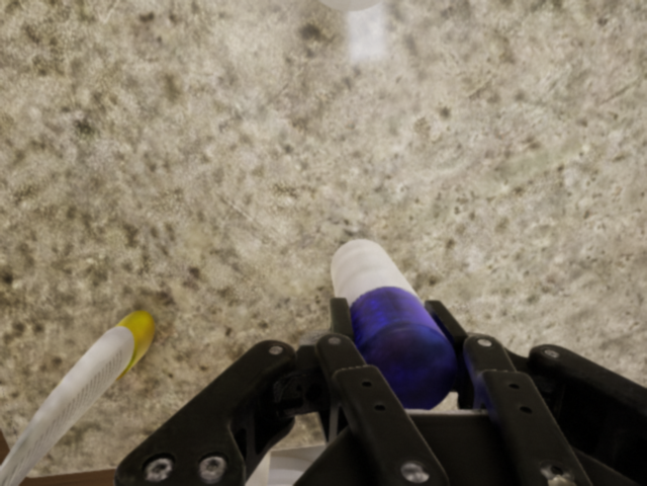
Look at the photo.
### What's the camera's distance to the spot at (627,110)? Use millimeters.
240

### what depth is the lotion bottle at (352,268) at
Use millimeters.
190

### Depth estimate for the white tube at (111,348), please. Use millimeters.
221

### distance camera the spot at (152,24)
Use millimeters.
218

